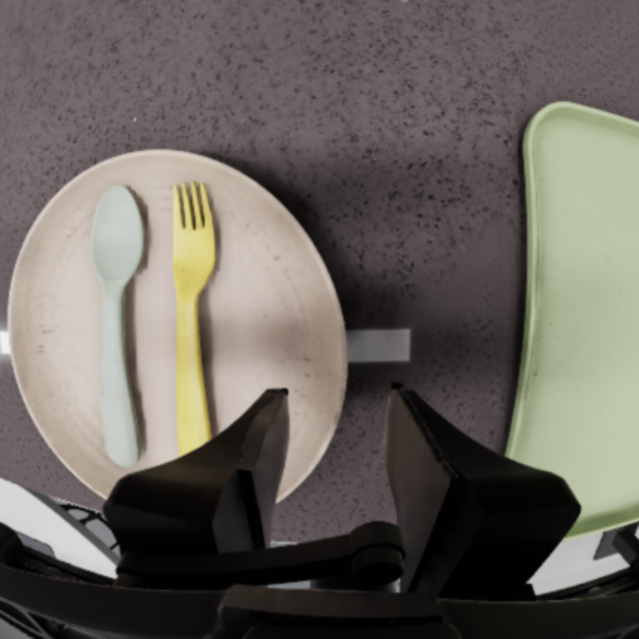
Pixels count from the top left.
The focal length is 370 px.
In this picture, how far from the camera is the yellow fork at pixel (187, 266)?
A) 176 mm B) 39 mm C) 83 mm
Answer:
A)
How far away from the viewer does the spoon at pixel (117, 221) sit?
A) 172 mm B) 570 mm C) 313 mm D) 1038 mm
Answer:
A)
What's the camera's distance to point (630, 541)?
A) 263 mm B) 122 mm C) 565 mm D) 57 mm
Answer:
A)
